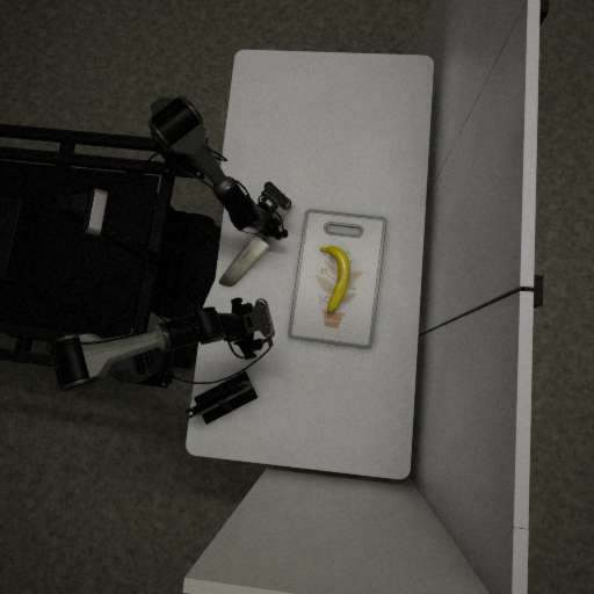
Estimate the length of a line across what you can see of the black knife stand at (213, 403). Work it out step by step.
Actual size ~ 18.4 cm
Edge pixels: (188, 417), (251, 384)
Apparent size = sqrt((251 - 188)**2 + (417 - 384)**2) = 71 px
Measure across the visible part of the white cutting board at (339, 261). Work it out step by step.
Actual size ~ 36.8 cm
Edge pixels: (329, 344), (345, 213)
Apparent size = sqrt((345 - 329)**2 + (344 - 213)**2) = 132 px
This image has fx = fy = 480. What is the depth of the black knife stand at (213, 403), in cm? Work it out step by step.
Distance from the camera = focal length * actual size / apparent size = 480 * 18.4 / 71 = 124.4 cm
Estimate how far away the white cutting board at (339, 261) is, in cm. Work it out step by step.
Distance from the camera = focal length * actual size / apparent size = 480 * 36.8 / 132 = 133.8 cm
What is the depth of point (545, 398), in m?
1.935
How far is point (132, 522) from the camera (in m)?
1.994
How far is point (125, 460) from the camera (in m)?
2.037
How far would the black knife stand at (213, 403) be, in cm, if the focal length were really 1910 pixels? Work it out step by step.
Distance from the camera = focal length * actual size / apparent size = 1910 * 18.4 / 71 = 495.0 cm
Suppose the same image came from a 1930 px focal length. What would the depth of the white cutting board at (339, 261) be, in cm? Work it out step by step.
Distance from the camera = focal length * actual size / apparent size = 1930 * 36.8 / 132 = 538.1 cm
